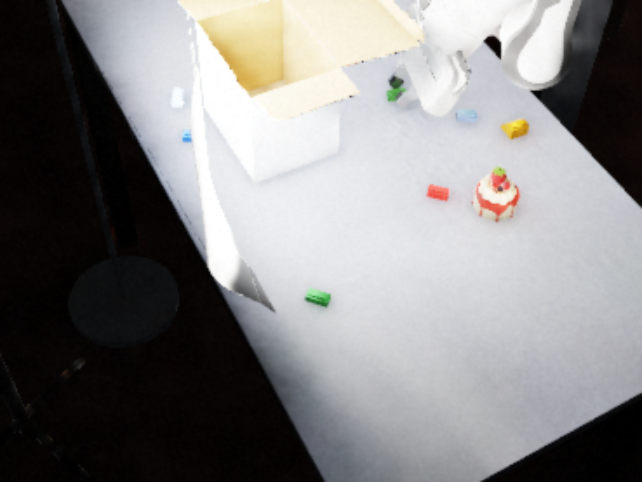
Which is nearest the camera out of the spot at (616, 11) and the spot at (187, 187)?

the spot at (187, 187)

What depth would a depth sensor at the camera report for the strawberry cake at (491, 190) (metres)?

1.37 m

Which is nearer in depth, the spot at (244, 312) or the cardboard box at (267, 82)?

the spot at (244, 312)

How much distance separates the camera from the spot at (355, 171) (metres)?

1.45 m

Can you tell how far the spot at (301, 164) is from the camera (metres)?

1.45 m

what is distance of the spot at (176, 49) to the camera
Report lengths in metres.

1.62 m

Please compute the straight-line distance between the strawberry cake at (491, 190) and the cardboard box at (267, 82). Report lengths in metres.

0.42 m

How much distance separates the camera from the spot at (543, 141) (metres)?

1.50 m

